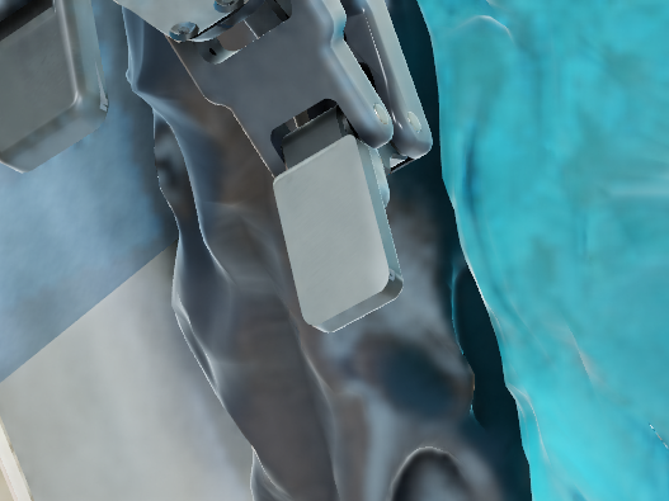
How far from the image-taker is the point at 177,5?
38.5 centimetres

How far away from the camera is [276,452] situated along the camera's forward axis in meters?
1.141

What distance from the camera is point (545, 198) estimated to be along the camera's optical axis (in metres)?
0.896

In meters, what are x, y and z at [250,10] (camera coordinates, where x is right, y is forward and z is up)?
(-0.017, 0.393, 0.050)

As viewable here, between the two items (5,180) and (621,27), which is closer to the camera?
(621,27)

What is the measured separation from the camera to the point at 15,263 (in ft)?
3.572

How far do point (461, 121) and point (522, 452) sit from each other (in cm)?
27.4

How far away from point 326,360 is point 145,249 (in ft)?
0.580

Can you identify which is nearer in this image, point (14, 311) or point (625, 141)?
point (625, 141)

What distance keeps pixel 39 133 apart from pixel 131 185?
0.838 meters

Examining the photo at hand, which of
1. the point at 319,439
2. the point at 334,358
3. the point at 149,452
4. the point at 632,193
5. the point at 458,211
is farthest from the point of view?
the point at 149,452

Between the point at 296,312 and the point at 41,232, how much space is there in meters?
0.168

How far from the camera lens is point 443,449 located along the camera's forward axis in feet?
3.580

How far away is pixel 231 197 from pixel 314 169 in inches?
24.23

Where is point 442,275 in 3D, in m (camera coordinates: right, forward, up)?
(0.059, 1.025, -0.014)

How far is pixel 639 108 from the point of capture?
0.821 meters

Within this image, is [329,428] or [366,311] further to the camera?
[329,428]

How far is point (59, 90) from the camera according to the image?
12.31 inches

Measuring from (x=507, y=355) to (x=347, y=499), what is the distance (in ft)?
0.547

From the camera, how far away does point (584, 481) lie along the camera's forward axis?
996 mm

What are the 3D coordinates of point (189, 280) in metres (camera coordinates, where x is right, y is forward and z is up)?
(-0.085, 1.115, -0.018)

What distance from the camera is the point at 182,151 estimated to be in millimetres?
1049

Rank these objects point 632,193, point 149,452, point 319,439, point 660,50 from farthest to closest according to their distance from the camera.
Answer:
point 149,452 → point 319,439 → point 632,193 → point 660,50
